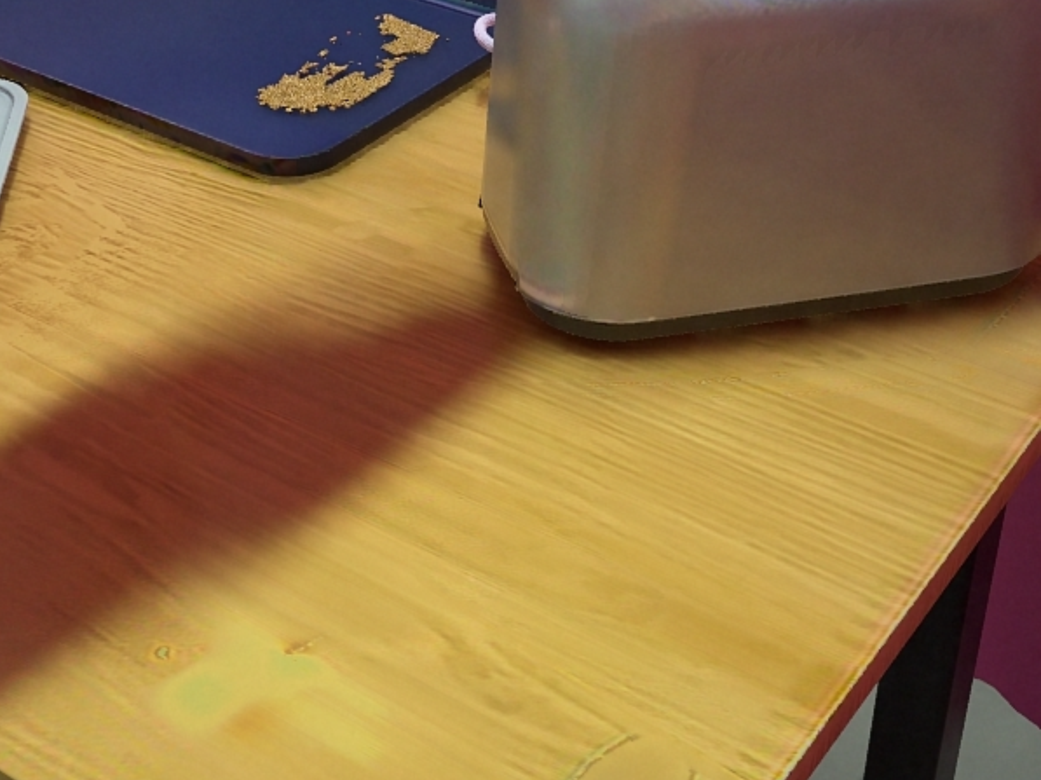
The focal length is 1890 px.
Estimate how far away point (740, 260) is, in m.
0.761
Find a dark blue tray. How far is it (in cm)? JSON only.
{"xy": [138, 39], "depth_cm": 104.5}
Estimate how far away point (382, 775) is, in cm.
59.3
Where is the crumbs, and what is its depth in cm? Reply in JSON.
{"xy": [292, 95], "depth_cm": 97.4}
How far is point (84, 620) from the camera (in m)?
0.658
